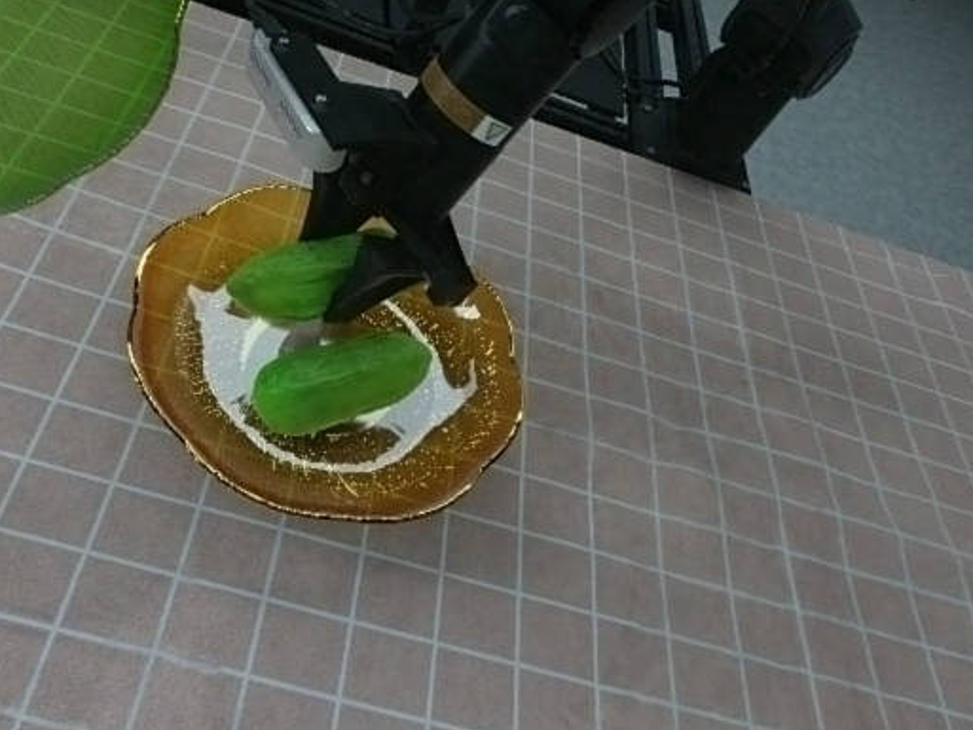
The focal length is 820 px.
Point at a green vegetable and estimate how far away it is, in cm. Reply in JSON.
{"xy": [391, 376], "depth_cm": 49.1}
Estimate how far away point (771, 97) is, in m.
0.730
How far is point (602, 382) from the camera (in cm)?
59.4
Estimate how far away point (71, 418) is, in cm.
46.0
